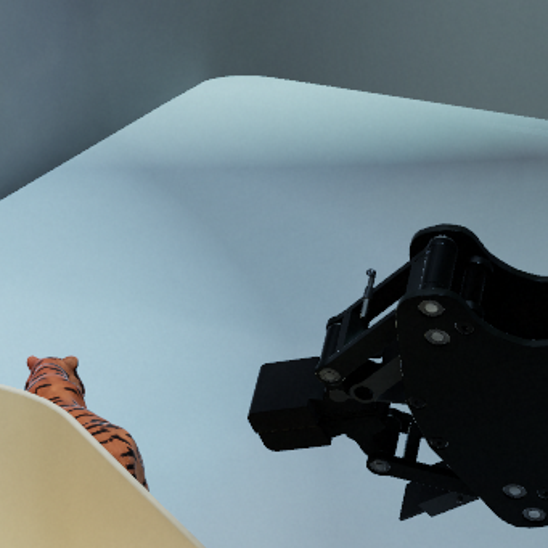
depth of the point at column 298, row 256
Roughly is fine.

116 cm

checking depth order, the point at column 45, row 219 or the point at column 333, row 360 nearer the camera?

The point at column 333, row 360

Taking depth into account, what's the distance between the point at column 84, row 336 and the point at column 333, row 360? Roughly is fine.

42 cm

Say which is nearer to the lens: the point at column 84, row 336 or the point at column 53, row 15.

The point at column 84, row 336

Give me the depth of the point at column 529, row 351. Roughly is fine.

65 cm

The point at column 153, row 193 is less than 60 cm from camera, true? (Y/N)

N

